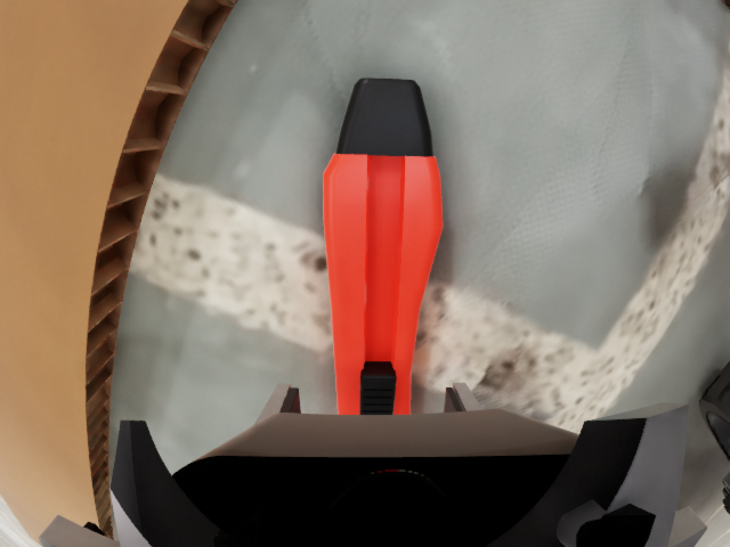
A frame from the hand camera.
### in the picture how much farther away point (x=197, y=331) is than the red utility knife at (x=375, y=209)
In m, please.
0.030 m

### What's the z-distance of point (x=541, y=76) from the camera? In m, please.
0.095 m

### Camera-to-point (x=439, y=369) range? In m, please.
0.137 m

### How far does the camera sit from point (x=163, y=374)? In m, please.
0.141 m

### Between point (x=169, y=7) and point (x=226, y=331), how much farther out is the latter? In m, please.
0.066 m

